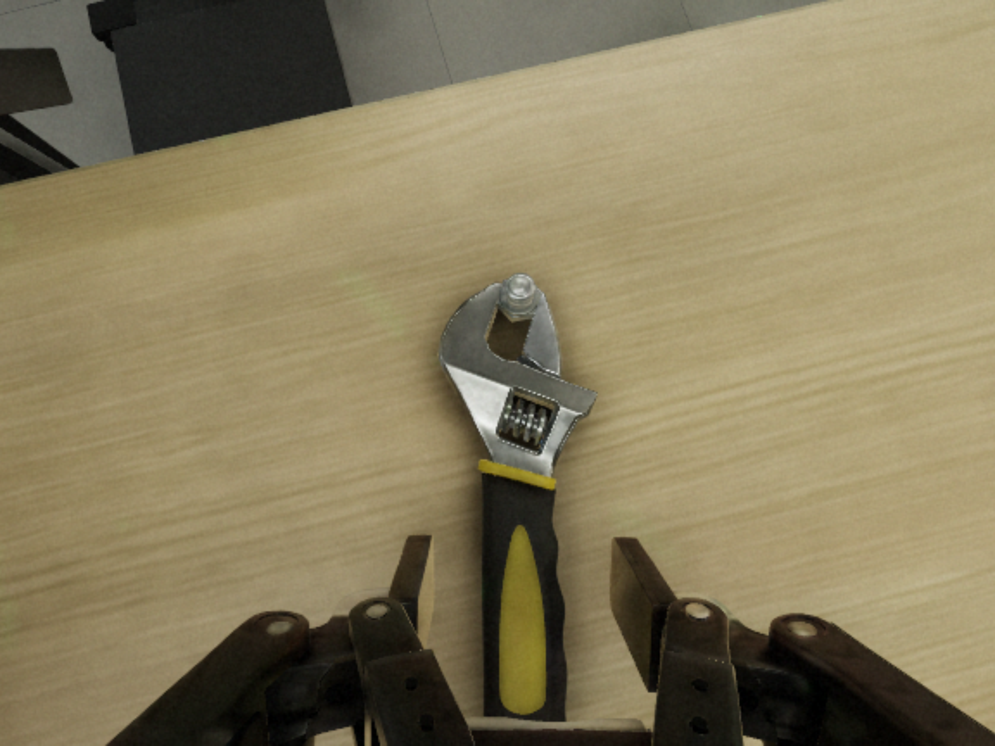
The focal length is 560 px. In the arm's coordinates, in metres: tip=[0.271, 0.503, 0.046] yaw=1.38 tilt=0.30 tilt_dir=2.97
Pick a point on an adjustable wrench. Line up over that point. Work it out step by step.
Adjustable wrench: at (538, 615)
Spot straight below the gripper: (518, 556)
Gap right in the image ≈ 0.007 m
Gap up in the image ≈ -0.018 m
Image right, in the arm's axes = (cos(yaw), sin(yaw)) = (cos(1.38), sin(1.38)) = (0.190, 0.982)
Image up, in the arm's axes = (-sin(yaw), cos(yaw)) = (-0.982, 0.190)
Move = gap right * image right + gap up * image up = 0.007 * (0.190, 0.982) + (-0.018) * (-0.982, 0.190) = (0.019, 0.003) m
New position = tip + move = (0.271, 0.503) + (0.019, 0.003) = (0.290, 0.506) m
Length of the move = sqrt(0.019^2 + 0.003^2) = 0.019 m
Already lined up (within 0.02 m)? 0.019 < 0.02, so yes
